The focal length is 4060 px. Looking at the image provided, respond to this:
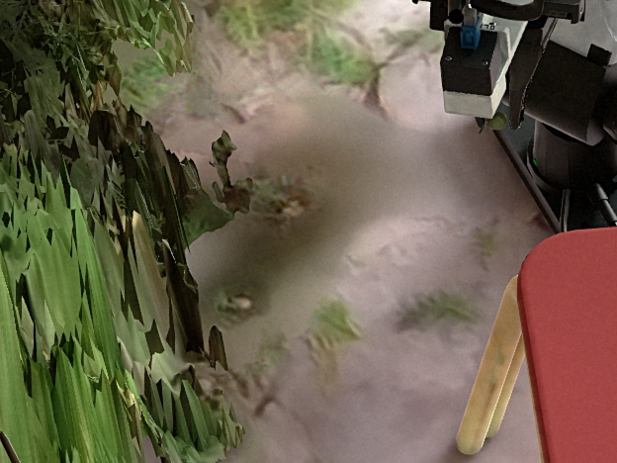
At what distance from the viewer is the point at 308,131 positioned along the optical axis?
2822 millimetres

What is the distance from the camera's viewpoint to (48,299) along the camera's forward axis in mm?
2578

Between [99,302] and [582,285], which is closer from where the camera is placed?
[582,285]

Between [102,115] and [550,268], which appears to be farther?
[102,115]

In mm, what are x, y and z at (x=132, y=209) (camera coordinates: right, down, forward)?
(-119, -15, 2741)

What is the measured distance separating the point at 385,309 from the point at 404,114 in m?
0.17

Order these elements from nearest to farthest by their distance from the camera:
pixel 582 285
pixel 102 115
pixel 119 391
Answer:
1. pixel 582 285
2. pixel 119 391
3. pixel 102 115

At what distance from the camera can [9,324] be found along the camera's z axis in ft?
8.12

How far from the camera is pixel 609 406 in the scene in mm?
2368

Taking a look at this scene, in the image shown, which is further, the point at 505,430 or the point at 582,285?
the point at 505,430

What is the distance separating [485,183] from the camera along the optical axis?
2794 mm

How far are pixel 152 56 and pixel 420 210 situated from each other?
0.760ft

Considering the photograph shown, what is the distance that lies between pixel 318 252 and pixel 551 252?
34.9cm

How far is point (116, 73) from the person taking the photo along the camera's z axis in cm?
279.4

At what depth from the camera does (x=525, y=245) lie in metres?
2.76

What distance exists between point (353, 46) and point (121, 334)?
324mm

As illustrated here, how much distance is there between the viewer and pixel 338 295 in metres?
2.73

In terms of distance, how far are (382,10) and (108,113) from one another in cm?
23.9

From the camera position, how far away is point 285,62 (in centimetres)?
286.0

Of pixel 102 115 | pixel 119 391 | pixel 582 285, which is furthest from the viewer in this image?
pixel 102 115

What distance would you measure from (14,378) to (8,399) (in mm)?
14

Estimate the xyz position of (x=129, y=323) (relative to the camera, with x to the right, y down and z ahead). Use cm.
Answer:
(-11.8, 6.0, 267.3)

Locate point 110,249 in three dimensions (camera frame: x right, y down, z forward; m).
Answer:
(-0.131, 0.012, 2.684)
